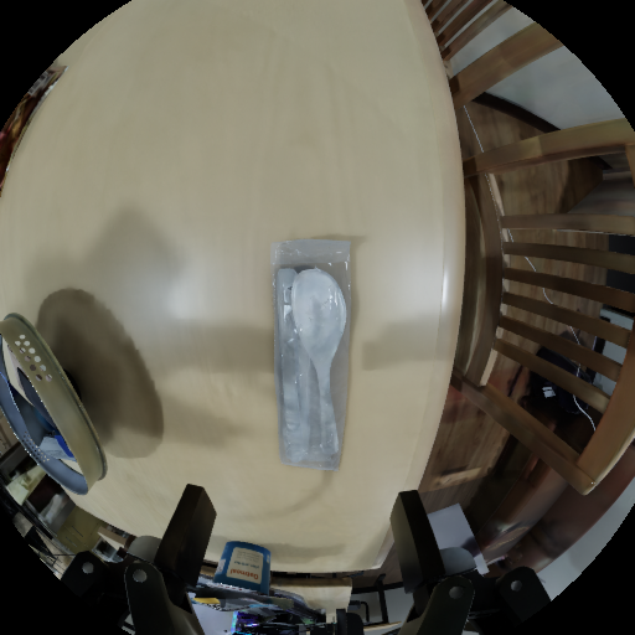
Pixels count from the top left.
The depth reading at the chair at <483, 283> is 0.421 m.
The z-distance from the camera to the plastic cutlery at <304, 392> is 0.170 m.
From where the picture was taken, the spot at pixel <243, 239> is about 0.154 m away.
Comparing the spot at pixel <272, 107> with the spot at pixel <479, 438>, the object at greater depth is the spot at pixel <479, 438>.
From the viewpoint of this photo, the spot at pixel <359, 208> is 0.149 m away.
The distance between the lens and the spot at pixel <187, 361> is 0.177 m.
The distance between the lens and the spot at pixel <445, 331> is 0.171 m.
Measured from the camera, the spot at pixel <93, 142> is 0.124 m away.
